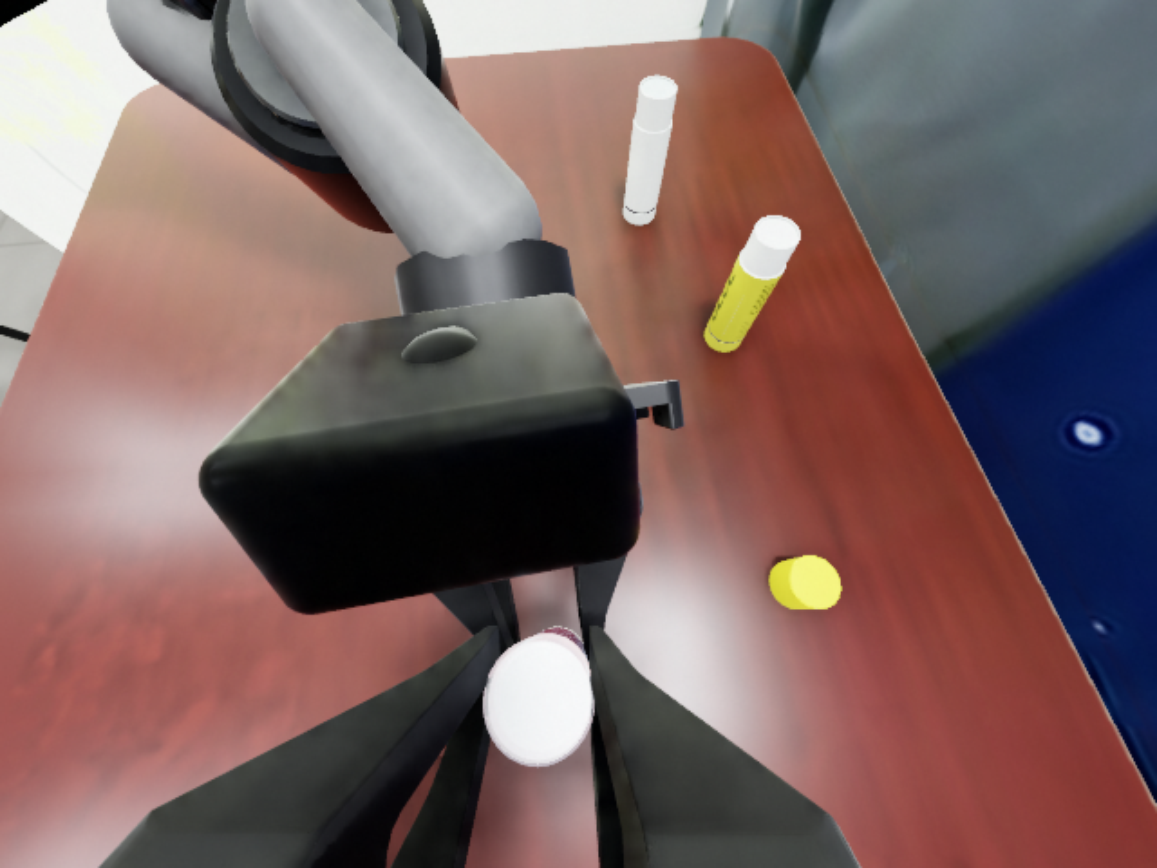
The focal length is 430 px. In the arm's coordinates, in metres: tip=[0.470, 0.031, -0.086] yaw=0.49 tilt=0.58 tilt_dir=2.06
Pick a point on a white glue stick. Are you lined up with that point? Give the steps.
White glue stick: at (657, 100)
Going straight down, the gripper lands at: (547, 644)
Error right in the image ≈ 0.054 m
Error up in the image ≈ 0.285 m
Image right, in the arm's axes = (cos(yaw), sin(yaw)) = (cos(0.49), sin(0.49)) = (0.882, 0.471)
Image up, in the arm's axes = (-sin(yaw), cos(yaw)) = (-0.471, 0.882)
Move = error right × image right + error up × image up = 0.054 × (0.882, 0.471) + 0.285 × (-0.471, 0.882) = (-0.087, 0.277) m
Goal = tip + move = (0.470, 0.031) + (-0.087, 0.277) = (0.383, 0.308) m
Length of the move = √((-0.087)² + 0.277²) = 0.290 m
Lined up (within 0.02 m)? 0.290 ≥ 0.02, so no
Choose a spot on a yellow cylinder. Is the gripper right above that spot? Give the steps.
Yellow cylinder: at (798, 590)
Going straight down, the gripper lands at: (547, 644)
Error right in the image ≈ 0.116 m
Error up in the image ≈ 0.018 m
Image right, in the arm's axes = (cos(yaw), sin(yaw)) = (cos(0.49), sin(0.49)) = (0.882, 0.471)
Image up, in the arm's axes = (-sin(yaw), cos(yaw)) = (-0.471, 0.882)
Move = error right × image right + error up × image up = 0.116 × (0.882, 0.471) + 0.018 × (-0.471, 0.882) = (0.094, 0.071) m
Goal = tip + move = (0.470, 0.031) + (0.094, 0.071) = (0.564, 0.102) m
Length of the move = √(0.094² + 0.071²) = 0.118 m
Lined up (within 0.02 m)? 0.118 ≥ 0.02, so no
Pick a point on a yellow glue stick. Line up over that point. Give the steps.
Yellow glue stick: at (761, 266)
Going straight down, the gripper lands at: (547, 644)
Error right in the image ≈ 0.102 m
Error up in the image ≈ 0.171 m
Image right, in the arm's axes = (cos(yaw), sin(yaw)) = (cos(0.49), sin(0.49)) = (0.882, 0.471)
Image up, in the arm's axes = (-sin(yaw), cos(yaw)) = (-0.471, 0.882)
Move = error right × image right + error up × image up = 0.102 × (0.882, 0.471) + 0.171 × (-0.471, 0.882) = (0.009, 0.199) m
Goal = tip + move = (0.470, 0.031) + (0.009, 0.199) = (0.479, 0.230) m
Length of the move = √(0.009² + 0.199²) = 0.199 m
Lined up before moving (within 0.02 m)? 0.199 ≥ 0.02, so no
